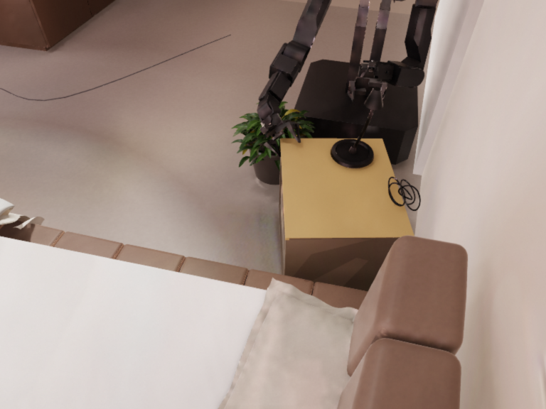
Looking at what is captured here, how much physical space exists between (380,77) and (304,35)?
36.8cm

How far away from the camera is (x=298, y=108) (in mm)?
2058

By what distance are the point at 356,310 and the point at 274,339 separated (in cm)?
20.0

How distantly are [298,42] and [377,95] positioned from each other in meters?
0.581

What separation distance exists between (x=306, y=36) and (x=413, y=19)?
45.3 cm

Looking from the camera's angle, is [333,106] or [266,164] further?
[333,106]

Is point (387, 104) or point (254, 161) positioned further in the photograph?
point (387, 104)

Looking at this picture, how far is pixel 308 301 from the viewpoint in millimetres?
1018

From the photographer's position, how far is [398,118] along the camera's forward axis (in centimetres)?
200.9

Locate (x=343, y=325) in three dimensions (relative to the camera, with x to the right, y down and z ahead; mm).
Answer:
(151, 258, 880)

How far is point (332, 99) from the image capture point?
6.958 ft

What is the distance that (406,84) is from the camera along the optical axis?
182.4cm

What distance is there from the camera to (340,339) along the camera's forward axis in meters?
0.835

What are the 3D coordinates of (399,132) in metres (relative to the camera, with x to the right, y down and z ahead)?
(0.602, -0.342, 1.953)

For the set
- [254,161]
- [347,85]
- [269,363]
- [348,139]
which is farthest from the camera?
[347,85]

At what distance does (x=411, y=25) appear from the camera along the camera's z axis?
173.6cm

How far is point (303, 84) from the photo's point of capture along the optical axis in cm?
221.9

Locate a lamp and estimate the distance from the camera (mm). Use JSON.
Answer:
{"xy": [339, 152], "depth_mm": 1544}
